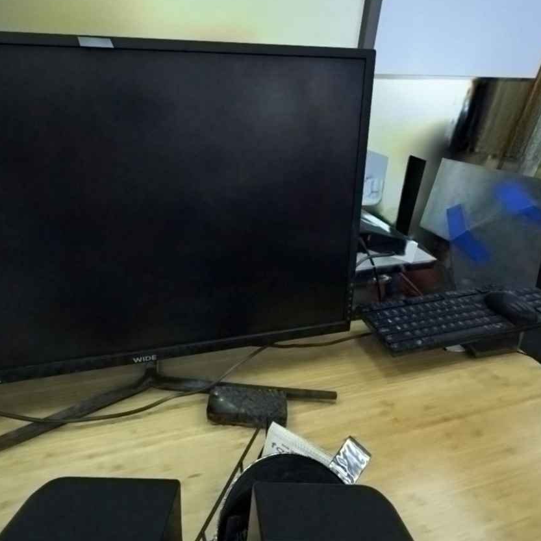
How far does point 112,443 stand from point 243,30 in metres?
1.672

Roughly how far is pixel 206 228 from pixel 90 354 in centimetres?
26.1

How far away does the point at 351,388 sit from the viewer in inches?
20.61

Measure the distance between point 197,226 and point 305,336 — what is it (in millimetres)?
268

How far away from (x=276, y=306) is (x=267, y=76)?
0.330 metres

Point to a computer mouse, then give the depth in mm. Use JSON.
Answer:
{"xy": [501, 304], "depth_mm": 608}

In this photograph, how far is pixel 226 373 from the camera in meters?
0.481

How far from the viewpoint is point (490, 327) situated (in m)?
0.582

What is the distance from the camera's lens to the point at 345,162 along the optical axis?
452mm

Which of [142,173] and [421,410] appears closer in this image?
[142,173]

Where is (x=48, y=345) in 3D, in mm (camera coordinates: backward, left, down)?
(-403, 325, 109)

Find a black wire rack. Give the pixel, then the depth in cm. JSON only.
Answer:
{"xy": [198, 538], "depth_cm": 24.3}

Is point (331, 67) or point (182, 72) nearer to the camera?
point (182, 72)

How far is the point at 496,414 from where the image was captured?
1.644 feet

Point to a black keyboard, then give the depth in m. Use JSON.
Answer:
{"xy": [397, 330], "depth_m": 0.557}

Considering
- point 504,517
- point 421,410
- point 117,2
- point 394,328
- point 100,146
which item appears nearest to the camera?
point 100,146

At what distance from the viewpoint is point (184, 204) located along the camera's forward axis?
401 millimetres

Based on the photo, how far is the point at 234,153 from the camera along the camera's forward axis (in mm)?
401

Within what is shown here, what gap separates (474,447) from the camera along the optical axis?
0.451 metres

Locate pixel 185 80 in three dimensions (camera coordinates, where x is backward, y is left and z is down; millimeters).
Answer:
(-359, 108, -235)

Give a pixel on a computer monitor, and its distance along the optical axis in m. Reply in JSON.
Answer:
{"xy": [246, 144], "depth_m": 0.402}
